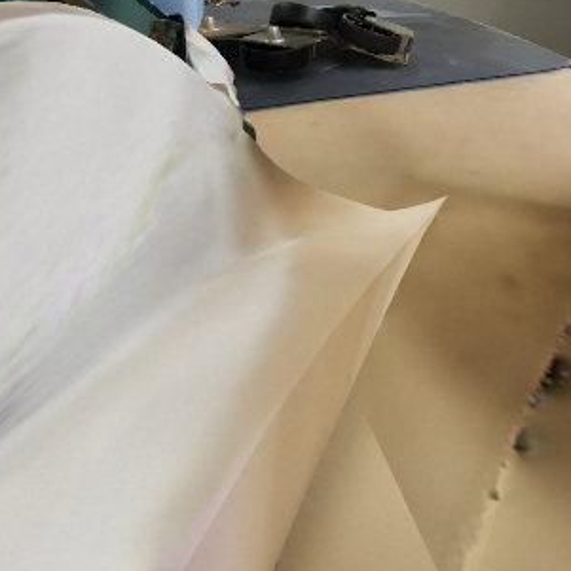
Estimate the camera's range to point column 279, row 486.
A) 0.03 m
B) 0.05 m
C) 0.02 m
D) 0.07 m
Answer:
B
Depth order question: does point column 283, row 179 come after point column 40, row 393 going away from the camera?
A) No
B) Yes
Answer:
B
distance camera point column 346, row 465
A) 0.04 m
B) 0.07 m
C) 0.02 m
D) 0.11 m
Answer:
B
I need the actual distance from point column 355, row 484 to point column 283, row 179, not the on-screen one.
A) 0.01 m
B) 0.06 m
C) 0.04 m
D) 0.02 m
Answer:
B
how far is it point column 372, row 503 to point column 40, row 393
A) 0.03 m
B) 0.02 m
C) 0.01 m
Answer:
A
